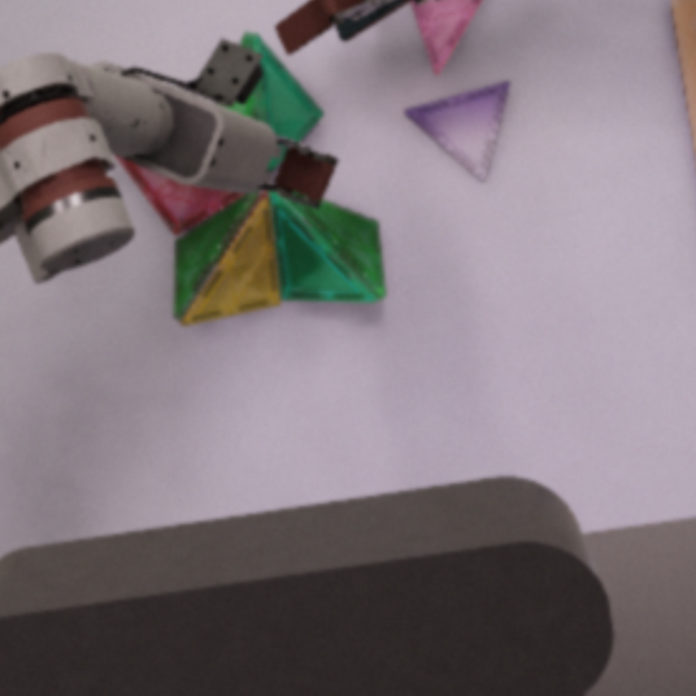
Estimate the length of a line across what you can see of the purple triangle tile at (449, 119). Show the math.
Physical size ≈ 6.1 cm
Opposite edges: (408, 108), (498, 132)
Size in the image = √((498 − 408)² + (132 − 108)²) = 93 px
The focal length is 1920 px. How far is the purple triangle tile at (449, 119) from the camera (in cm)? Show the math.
Depth = focal length × physical size / size in the image = 1920 × 6.1 / 93 = 125.9 cm
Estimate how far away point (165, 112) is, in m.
0.994
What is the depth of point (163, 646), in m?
0.446
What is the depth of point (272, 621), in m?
0.442
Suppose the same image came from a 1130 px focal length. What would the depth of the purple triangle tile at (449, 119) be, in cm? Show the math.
Depth = focal length × physical size / size in the image = 1130 × 6.1 / 93 = 74.1 cm
